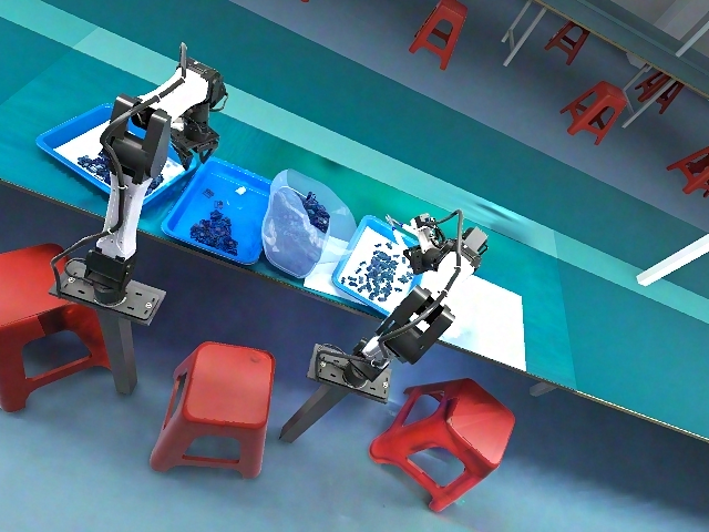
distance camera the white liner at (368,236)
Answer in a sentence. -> Relative to the camera, the white liner at (368,236) sits at a depth of 1.40 metres.
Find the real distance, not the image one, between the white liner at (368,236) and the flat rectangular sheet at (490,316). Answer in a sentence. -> The vector from the white liner at (368,236) to the flat rectangular sheet at (490,316) has a length of 0.49 metres.
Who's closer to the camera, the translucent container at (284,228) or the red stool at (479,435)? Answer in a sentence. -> The nearer to the camera, of the translucent container at (284,228) and the red stool at (479,435), is the translucent container.
